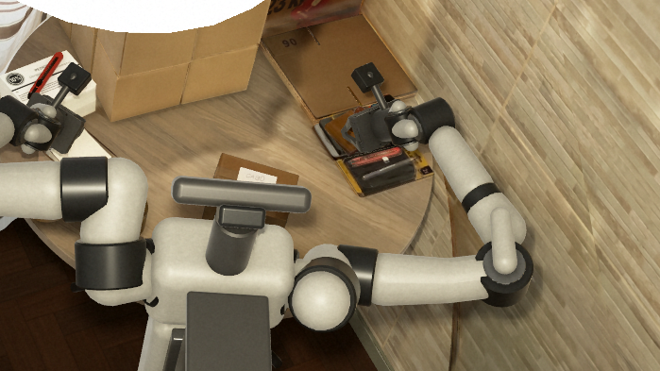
From where this photo was taken, how far away is the box at pixel <122, 103>? Roughly is fine. Reply in plain English.
The camera is 2.3 meters from the box at pixel <122, 103>.

Quick one: depth of pixel <186, 244>? Roughly is fine. Reply in plain English.
The depth is 1.6 meters.

Tell me how far into the scene the red utility knife at pixel <53, 64> sits, measured from the camera. Roughly is fine. Reply in plain English.
About 2.3 meters.

How far is pixel <447, 45> from where the picture was taken? Roughly is fine. Reply in plain English.
It's roughly 2.4 meters from the lens.

